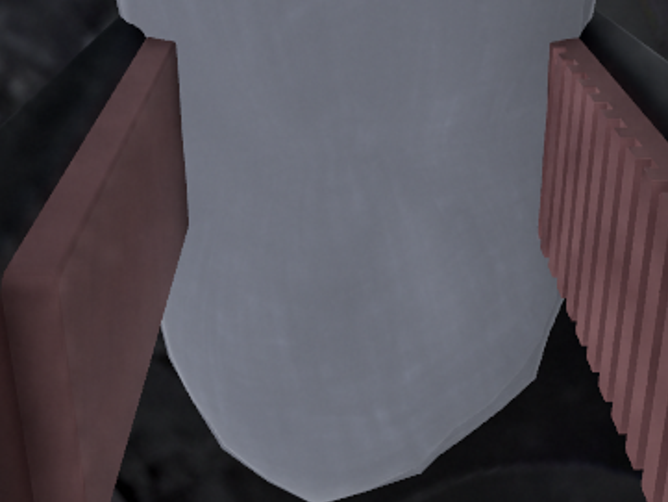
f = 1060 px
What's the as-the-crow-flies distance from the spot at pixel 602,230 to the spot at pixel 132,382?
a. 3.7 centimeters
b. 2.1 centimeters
a

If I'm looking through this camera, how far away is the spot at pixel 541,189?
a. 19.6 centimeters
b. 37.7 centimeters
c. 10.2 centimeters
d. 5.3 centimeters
c

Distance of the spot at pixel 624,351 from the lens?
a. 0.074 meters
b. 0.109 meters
a

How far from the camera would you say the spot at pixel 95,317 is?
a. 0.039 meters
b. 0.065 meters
b

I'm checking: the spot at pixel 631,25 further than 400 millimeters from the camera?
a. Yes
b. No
b

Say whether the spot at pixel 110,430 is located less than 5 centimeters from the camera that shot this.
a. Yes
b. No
b

